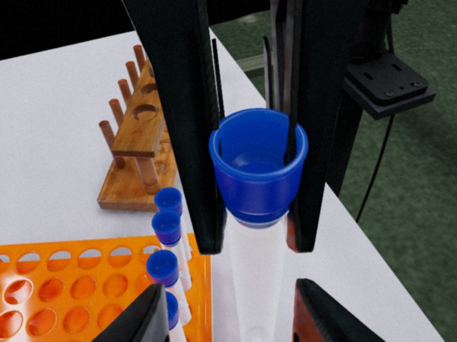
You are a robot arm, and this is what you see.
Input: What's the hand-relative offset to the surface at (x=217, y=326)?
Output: 0.4cm left, then 15.4cm down, then 14.6cm forward.
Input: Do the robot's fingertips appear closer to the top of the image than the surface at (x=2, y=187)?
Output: No.
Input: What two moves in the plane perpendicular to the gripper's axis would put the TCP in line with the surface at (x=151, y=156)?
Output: 5.4cm left, then 4.2cm down.
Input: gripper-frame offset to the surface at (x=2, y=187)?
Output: 21.8cm left, then 10.2cm down, then 28.2cm forward.
